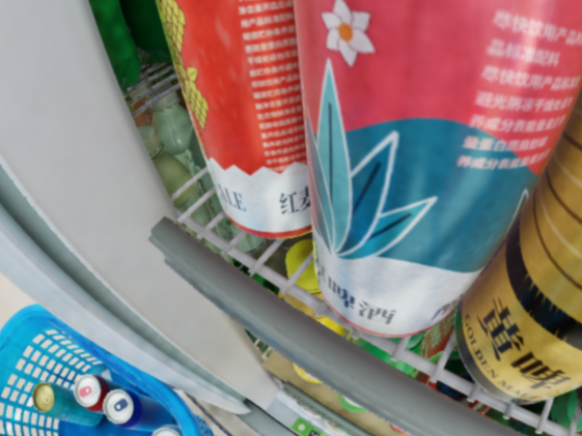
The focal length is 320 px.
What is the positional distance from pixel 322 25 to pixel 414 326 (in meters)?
0.098

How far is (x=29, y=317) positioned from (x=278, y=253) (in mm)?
579

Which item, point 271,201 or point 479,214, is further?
point 271,201

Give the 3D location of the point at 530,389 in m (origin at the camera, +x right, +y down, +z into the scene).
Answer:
(0.076, 0.055, 0.072)

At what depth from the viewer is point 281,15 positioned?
0.244ft

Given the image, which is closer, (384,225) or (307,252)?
(384,225)

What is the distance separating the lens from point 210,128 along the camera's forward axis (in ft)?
0.353

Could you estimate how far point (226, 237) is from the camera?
0.375 meters

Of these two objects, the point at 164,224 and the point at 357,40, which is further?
the point at 164,224

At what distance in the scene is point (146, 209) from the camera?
157 millimetres

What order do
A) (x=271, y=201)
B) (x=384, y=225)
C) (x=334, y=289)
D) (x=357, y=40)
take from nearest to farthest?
(x=357, y=40)
(x=384, y=225)
(x=334, y=289)
(x=271, y=201)

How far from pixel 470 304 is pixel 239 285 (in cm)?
8.3

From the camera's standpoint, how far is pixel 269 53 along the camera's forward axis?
0.269 ft

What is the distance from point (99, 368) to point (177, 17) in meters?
0.728

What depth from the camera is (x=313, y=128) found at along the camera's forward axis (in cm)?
6.7

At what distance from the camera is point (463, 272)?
0.246ft

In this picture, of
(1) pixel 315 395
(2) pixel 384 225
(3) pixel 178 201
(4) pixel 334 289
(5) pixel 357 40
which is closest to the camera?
(5) pixel 357 40

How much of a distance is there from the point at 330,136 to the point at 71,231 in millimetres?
126

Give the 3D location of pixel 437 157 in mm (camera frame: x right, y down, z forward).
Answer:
(24, -10, 48)

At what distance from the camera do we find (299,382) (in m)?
0.366

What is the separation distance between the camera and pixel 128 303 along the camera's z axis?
17.0 centimetres

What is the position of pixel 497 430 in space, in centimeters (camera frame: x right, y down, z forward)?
(6.5, 6.7, 7.0)

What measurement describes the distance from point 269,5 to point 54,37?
8.2 centimetres
